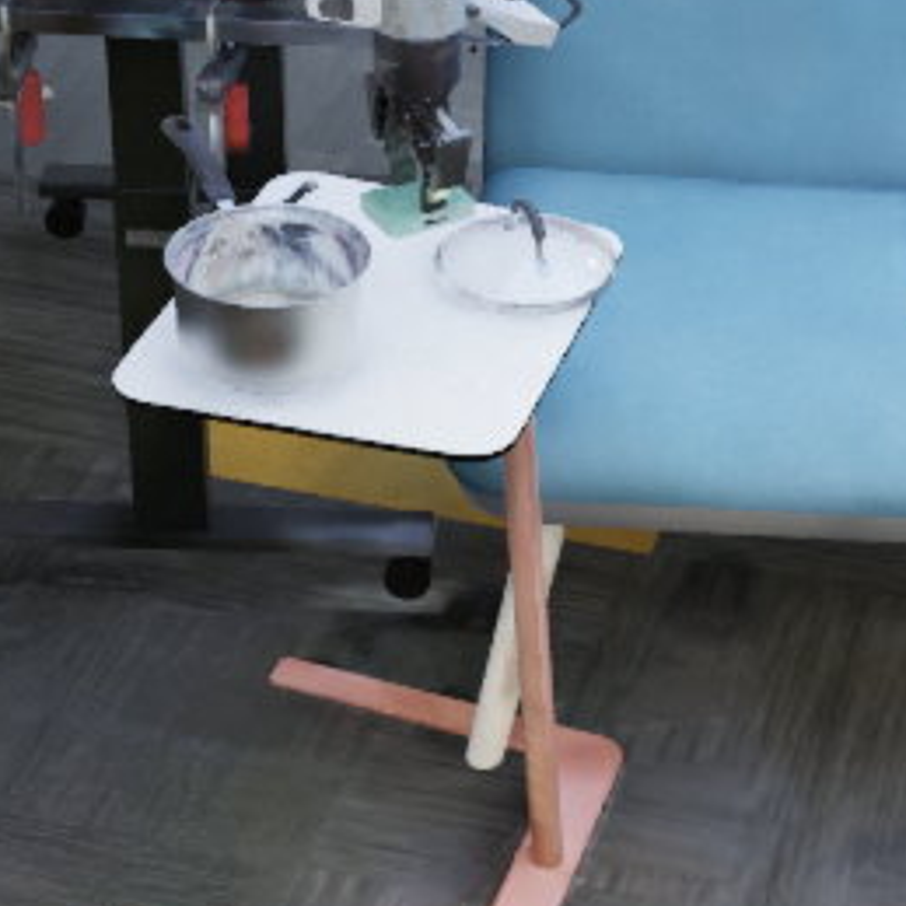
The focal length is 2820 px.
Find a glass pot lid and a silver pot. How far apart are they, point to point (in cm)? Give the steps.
Glass pot lid: pixel (522, 274), depth ≈ 255.8 cm
Silver pot: pixel (260, 323), depth ≈ 235.6 cm
Gap in the image plane ≈ 20.7 cm
Depth gap = 255.8 - 235.6 = 20.2 cm
Straight-line distance = √(gap in the image plane² + depth gap²) = √(20.7² + 20.2²) = 28.9 cm
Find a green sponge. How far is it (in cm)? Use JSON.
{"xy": [397, 201], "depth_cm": 238.8}
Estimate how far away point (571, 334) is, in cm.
252.1
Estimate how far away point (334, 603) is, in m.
3.168
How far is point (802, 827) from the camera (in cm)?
289.4
